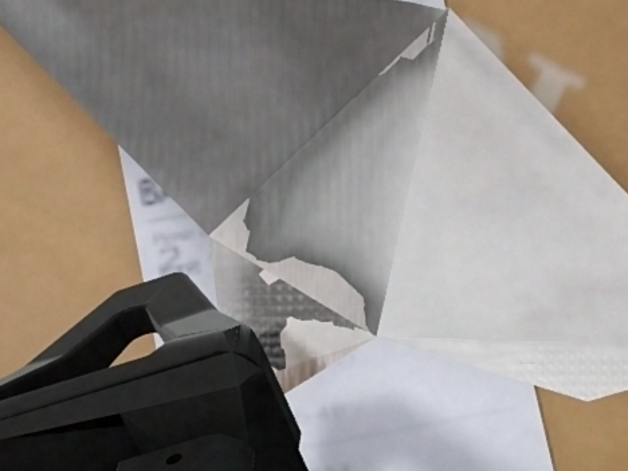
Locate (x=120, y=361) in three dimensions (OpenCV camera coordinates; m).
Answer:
(-0.041, 0.027, 0.460)

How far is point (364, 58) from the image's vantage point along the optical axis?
18.60 inches

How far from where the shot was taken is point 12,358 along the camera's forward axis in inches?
18.08

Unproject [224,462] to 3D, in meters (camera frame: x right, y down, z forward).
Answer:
(-0.012, 0.031, 0.297)

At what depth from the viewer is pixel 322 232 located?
1.416ft

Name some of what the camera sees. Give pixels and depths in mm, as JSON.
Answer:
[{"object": "folded paper sheet", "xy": [334, 187], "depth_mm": 443}]

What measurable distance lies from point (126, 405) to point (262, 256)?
0.125 m

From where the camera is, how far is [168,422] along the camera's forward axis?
30.8 cm

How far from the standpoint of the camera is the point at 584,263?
17.37 inches

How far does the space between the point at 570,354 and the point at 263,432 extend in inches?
4.55

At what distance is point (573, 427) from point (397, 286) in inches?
2.73

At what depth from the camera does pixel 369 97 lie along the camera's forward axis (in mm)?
465

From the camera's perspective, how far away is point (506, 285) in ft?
1.397

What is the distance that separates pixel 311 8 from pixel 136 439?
7.30 inches

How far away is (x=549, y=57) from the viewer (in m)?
0.482
